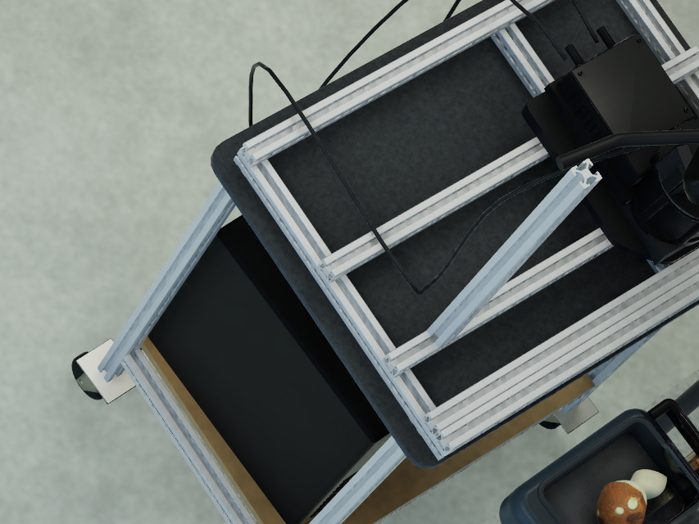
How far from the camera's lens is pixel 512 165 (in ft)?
10.22

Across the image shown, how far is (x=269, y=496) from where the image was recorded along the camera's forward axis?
11.384 feet

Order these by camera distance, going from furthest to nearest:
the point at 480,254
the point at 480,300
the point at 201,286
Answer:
the point at 201,286, the point at 480,254, the point at 480,300

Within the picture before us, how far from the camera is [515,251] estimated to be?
2.83m

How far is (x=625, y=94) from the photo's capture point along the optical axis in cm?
307.8

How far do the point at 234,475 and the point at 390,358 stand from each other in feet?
1.72

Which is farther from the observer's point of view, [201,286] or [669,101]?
[201,286]

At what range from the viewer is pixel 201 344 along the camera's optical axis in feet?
11.18

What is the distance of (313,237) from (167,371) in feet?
1.65

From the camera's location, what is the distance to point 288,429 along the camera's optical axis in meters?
3.35

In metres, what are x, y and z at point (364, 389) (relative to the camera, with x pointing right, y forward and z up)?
(0.013, 3.026, -0.116)

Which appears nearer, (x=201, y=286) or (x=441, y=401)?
(x=441, y=401)

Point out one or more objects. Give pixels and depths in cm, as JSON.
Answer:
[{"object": "toy mushroom", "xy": [622, 500], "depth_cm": 295.0}]

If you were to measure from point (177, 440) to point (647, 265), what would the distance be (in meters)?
0.60

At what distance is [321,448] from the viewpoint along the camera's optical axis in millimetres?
3308

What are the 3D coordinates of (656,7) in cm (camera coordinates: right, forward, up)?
(30.2, 326.6, 25.0)

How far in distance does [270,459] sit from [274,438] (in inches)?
1.73

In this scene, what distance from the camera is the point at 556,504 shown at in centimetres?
298.2
